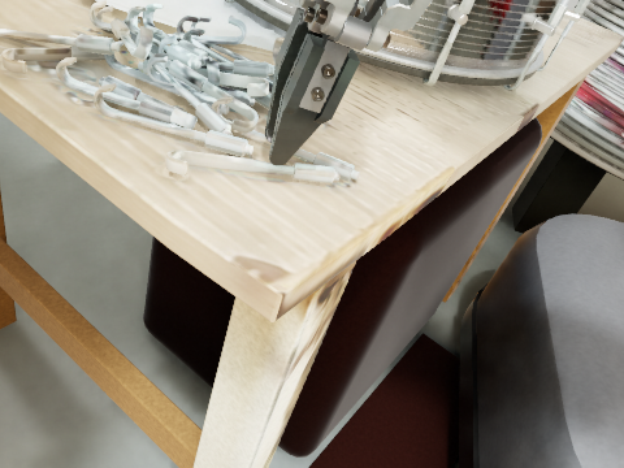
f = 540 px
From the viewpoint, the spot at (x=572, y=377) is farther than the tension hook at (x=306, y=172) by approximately 10.5 in.
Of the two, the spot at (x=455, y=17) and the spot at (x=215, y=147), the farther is the spot at (x=455, y=17).
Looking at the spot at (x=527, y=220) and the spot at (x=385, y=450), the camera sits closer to the spot at (x=385, y=450).
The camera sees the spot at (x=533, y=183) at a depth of 45.8 in.
